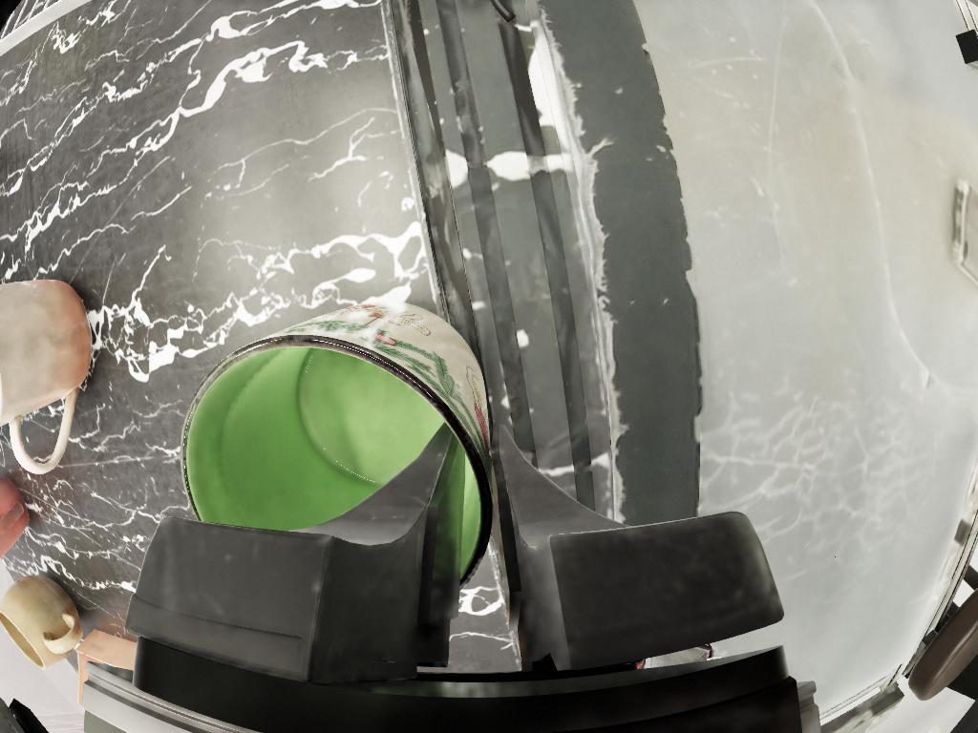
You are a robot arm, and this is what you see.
1. Are my finger tips less than 0.1 m off from the peach cup at (x=53, y=342)?
A: No
B: Yes
A
